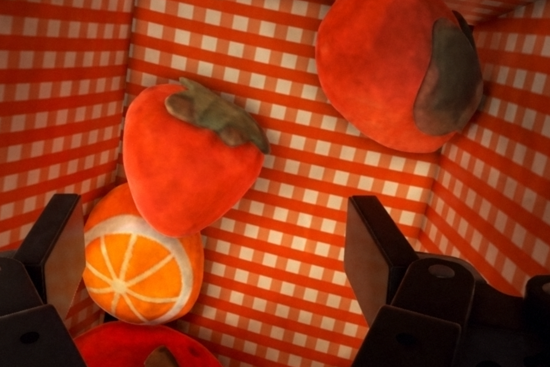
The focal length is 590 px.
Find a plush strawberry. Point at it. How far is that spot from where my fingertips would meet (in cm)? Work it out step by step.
Where the fingertips would meet: at (214, 219), depth: about 15.9 cm
Plush strawberry: at (167, 150), depth: about 18.8 cm
Ahead = object depth - fingertip depth = 18.8 - 15.9 = 2.9 cm
Right of the fingertips: about -1.5 cm
Down from the fingertips: about -1.7 cm
Straight-line distance = sqrt(ahead^2 + right^2 + down^2) = sqrt(2.9^2 + (-1.5)^2 + (-1.7)^2) = 3.7 cm
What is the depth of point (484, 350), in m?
0.101
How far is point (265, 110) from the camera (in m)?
0.236
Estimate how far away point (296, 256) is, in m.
0.246
